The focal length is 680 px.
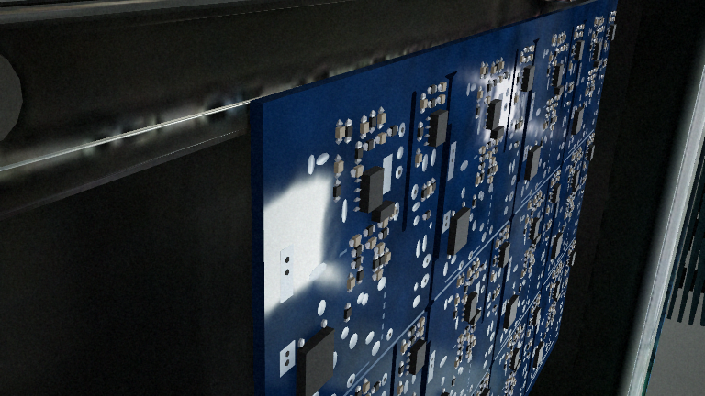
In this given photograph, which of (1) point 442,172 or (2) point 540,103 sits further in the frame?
(2) point 540,103

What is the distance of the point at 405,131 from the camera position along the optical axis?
9.7cm

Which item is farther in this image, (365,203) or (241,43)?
(365,203)

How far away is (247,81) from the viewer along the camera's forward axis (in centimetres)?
6.6

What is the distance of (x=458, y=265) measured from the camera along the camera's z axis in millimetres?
133

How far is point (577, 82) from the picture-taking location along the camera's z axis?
198 mm

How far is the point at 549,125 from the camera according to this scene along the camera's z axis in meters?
0.177

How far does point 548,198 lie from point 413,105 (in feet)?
0.363

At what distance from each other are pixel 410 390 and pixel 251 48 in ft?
0.261

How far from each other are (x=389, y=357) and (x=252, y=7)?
66 millimetres

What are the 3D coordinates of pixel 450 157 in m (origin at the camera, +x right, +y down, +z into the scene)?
(0.017, -0.007, 0.115)

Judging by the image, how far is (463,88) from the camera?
0.114 meters

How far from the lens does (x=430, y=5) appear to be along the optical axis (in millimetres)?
100

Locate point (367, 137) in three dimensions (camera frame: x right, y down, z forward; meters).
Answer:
(0.002, -0.008, 0.087)

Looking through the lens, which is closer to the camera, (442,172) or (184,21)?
(184,21)

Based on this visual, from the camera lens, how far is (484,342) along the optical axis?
16.6 cm
